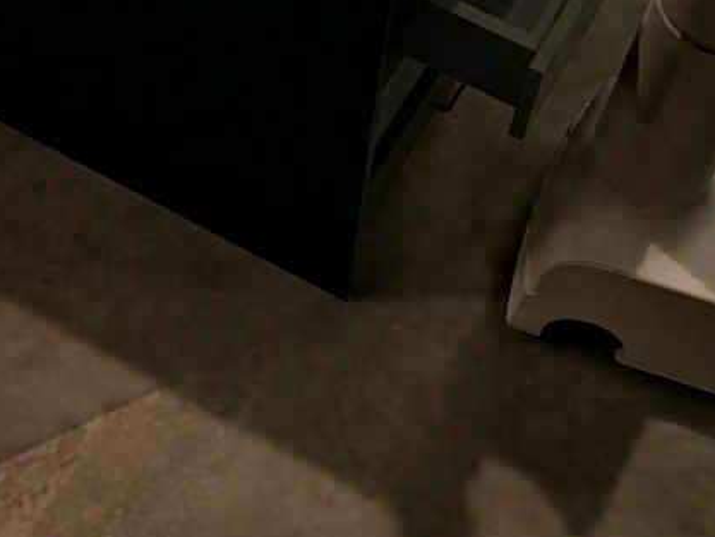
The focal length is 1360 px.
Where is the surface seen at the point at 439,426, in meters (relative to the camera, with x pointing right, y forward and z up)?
(0.126, 2.070, -0.241)

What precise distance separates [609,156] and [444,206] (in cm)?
43.2

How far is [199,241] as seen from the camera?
2190mm

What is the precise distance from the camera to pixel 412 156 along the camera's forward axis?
2.291 m

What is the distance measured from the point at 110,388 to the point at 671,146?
0.900 metres

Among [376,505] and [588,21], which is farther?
[376,505]

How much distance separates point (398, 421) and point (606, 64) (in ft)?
2.543

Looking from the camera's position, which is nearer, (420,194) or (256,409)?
(256,409)

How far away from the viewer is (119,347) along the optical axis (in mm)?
2094

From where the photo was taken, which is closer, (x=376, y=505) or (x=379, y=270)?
(x=376, y=505)

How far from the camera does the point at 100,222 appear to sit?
2193mm

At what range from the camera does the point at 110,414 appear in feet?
6.699

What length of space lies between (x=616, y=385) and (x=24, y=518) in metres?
0.922

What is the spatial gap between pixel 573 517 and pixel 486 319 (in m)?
0.342

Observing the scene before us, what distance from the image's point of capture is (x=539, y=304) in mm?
2033

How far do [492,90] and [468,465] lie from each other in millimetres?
658

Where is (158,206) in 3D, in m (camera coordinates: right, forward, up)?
(-0.325, 2.214, 0.101)

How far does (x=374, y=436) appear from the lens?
2055mm

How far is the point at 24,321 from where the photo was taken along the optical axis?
82.78 inches

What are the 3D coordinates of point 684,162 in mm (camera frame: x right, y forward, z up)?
(430, 1802, 139)

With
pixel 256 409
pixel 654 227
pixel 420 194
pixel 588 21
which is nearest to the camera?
pixel 588 21

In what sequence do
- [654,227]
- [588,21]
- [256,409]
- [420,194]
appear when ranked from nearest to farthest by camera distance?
1. [588,21]
2. [654,227]
3. [256,409]
4. [420,194]

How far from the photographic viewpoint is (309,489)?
200.9 centimetres
